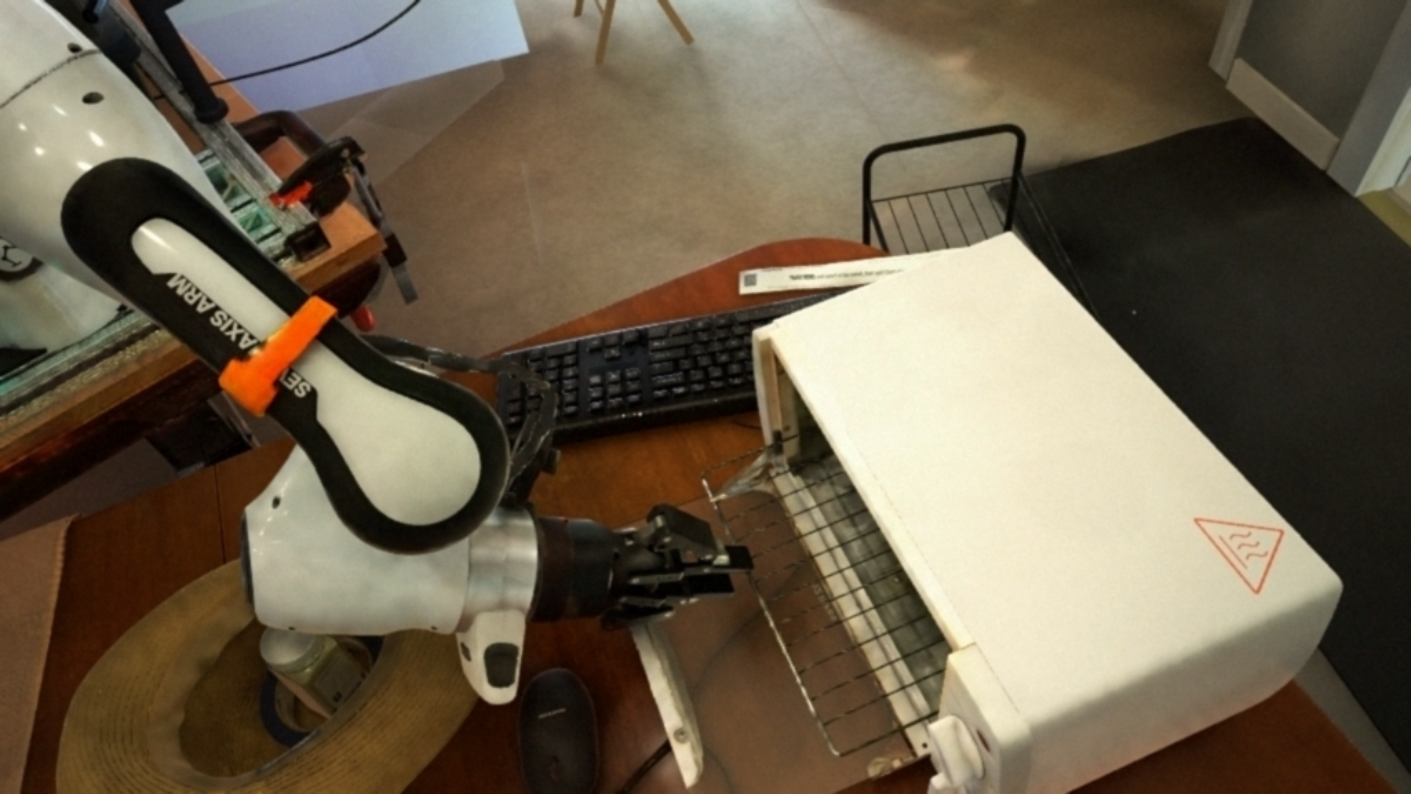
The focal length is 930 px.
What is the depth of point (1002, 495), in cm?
59.6
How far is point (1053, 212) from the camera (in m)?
2.166
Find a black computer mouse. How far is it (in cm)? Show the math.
Position in the image: (553, 767)
Edge pixels: (518, 734), (596, 729)
Size in pixels = sqrt((596 - 518)**2 + (734 - 729)**2) = 78 px
Real size ~ 6.0 cm
Distance from the camera = focal length * real size / size in pixels = 930 * 6.0 / 78 = 71.5 cm
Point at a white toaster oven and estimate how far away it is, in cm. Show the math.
Position in the image: (973, 405)
Edge pixels: (642, 661), (1213, 445)
Size in pixels = sqrt((1213 - 642)**2 + (661 - 445)**2) = 610 px
Real size ~ 43.7 cm
Distance from the camera = focal length * real size / size in pixels = 930 * 43.7 / 610 = 66.6 cm
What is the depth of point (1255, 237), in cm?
203.5
